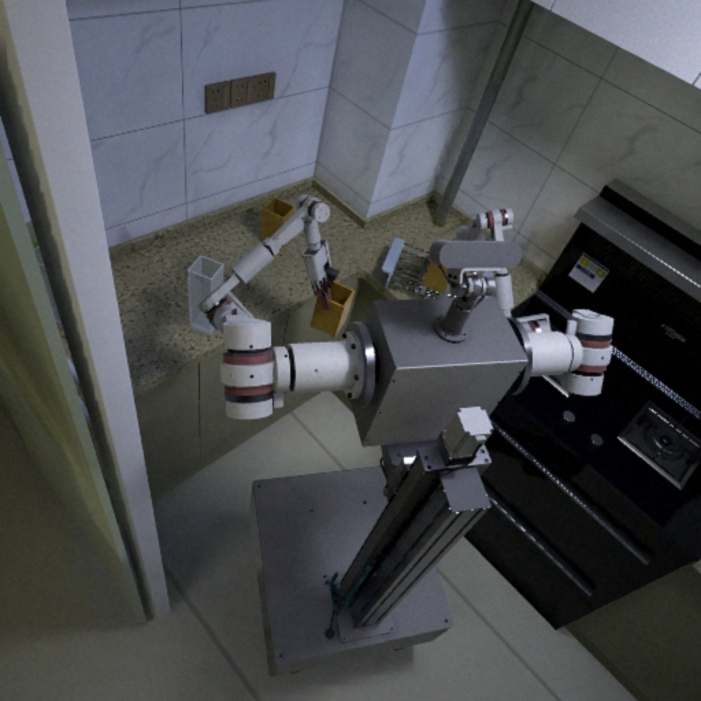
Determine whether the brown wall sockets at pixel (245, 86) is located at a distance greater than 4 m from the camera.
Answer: no
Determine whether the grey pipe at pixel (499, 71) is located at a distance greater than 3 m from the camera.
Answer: no
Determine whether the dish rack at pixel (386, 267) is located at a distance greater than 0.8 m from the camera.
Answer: yes
